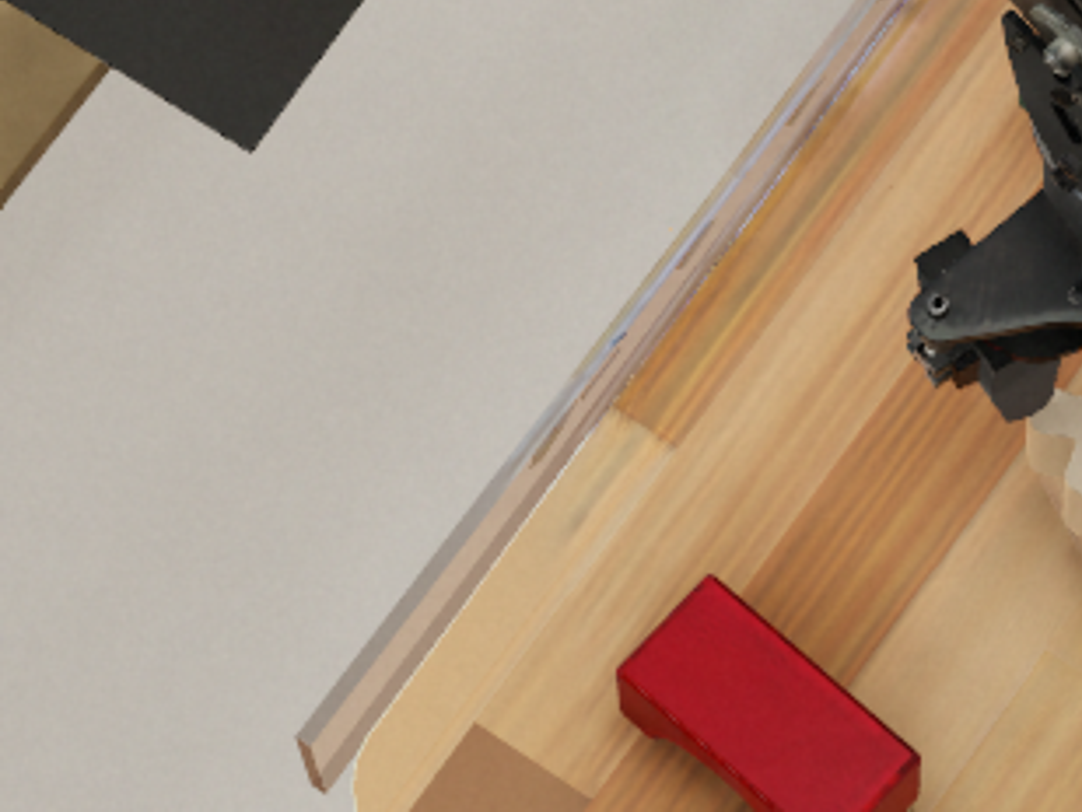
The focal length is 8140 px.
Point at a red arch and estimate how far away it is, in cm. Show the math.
Position in the image: (698, 656)
Endpoints: (725, 780), (822, 669)
Span in the image = sqrt((822 - 725)^2 + (780 - 669)^2) = 147 px
Real span: about 3.1 cm
Depth = focal length * real span / span in the image = 8140 * 3.1 / 147 = 171.7 cm
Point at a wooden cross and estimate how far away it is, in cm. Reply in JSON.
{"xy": [1062, 435], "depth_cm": 168.9}
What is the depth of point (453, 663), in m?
1.725
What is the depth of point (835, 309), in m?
1.756
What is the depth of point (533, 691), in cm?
172.3
